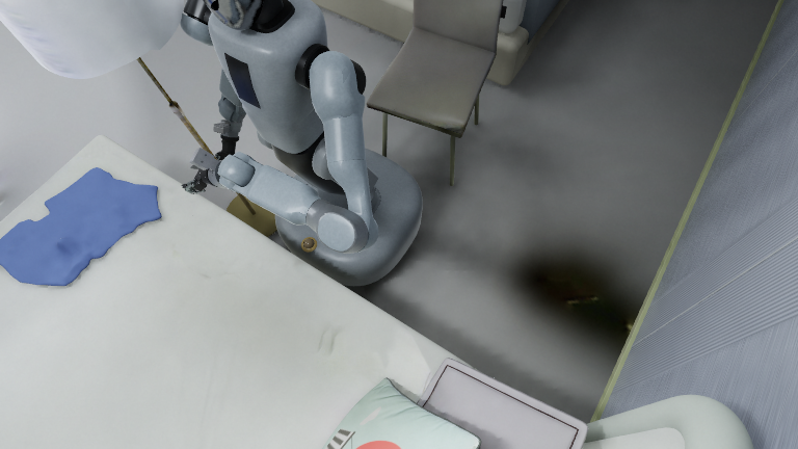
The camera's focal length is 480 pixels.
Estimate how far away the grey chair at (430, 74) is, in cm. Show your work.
Real size: about 39.6 cm
Endpoints: (392, 59), (478, 93)
Size in pixels = sqrt((478 - 392)^2 + (93 - 59)^2) = 92 px
Distance from the camera = focal length * real size / size in pixels = 480 * 39.6 / 92 = 206.6 cm
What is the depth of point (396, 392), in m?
1.307
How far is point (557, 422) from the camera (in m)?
1.165
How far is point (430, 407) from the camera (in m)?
1.301
